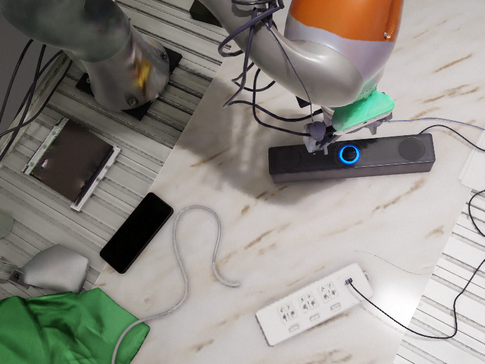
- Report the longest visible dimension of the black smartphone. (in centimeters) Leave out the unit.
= 17
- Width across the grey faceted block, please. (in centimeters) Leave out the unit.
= 9
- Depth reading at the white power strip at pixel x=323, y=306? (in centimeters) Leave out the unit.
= 93
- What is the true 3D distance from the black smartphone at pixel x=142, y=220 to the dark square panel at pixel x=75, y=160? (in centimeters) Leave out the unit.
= 23
